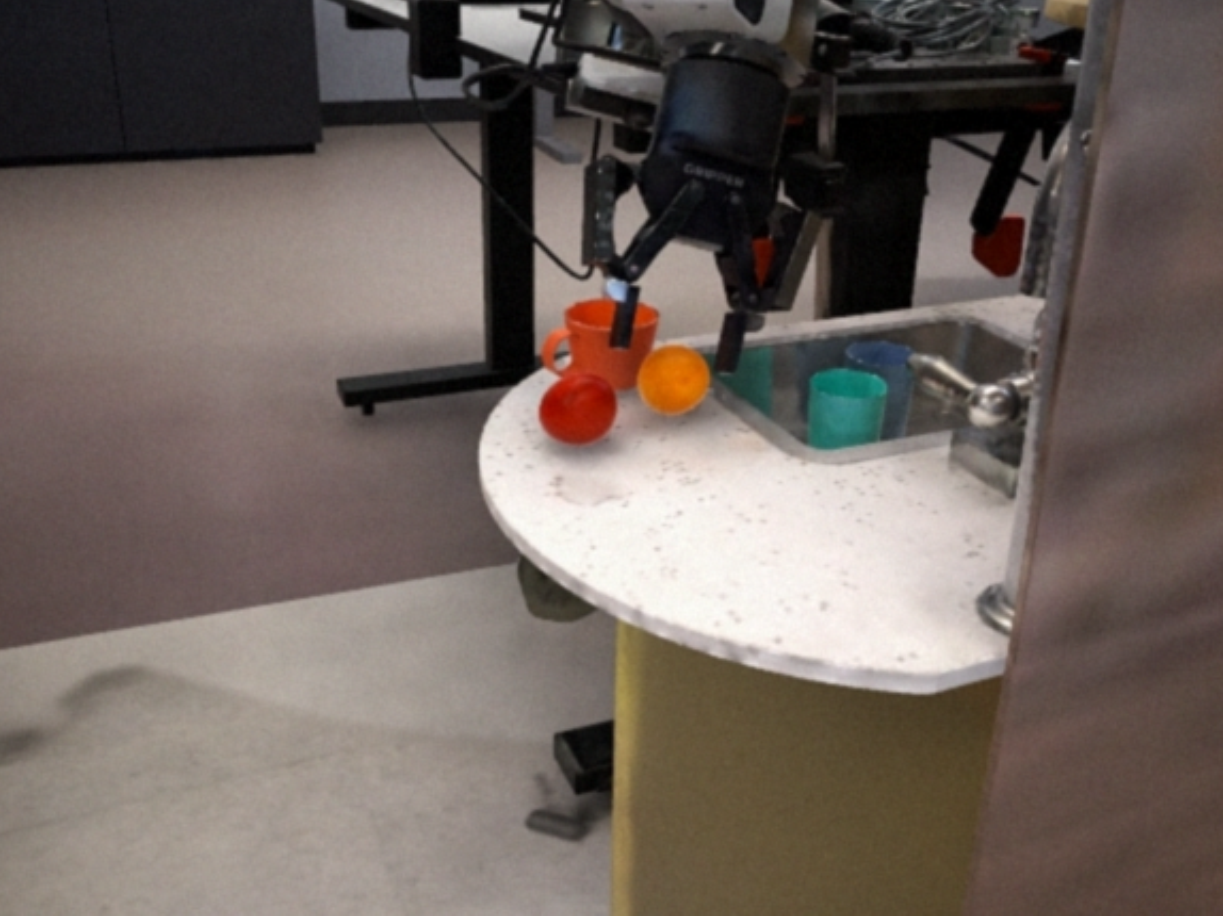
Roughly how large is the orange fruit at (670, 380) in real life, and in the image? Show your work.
Actual size ≈ 4.1 cm
Edge pixels: (637, 380), (709, 380)
Size in pixels = 709 - 637 = 72 px
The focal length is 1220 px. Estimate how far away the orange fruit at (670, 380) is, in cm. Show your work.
Depth = focal length * actual size / size in pixels = 1220 * 4.1 / 72 = 69.5 cm
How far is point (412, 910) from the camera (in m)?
1.083
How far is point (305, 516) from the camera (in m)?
1.743
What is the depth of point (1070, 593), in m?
0.489
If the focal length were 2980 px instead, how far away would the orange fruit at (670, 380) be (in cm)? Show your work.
Depth = focal length * actual size / size in pixels = 2980 * 4.1 / 72 = 169.7 cm
